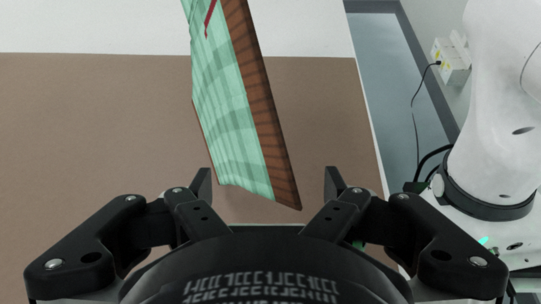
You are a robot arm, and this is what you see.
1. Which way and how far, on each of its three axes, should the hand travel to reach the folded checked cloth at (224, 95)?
left 33 millimetres, then up 39 millimetres, then forward 75 millimetres
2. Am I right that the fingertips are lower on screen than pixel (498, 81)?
yes
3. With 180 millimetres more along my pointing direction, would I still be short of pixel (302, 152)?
yes
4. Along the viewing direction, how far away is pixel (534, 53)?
339 millimetres
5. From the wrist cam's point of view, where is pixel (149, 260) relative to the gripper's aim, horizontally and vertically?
left 153 millimetres, then down 188 millimetres
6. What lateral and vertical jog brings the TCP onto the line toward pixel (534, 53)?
right 251 millimetres, then up 68 millimetres
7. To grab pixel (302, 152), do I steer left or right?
right
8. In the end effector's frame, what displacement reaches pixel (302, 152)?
right 53 millimetres, then down 91 millimetres, then forward 362 millimetres
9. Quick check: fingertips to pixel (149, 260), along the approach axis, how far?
203 millimetres
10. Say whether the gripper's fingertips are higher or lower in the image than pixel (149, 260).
higher
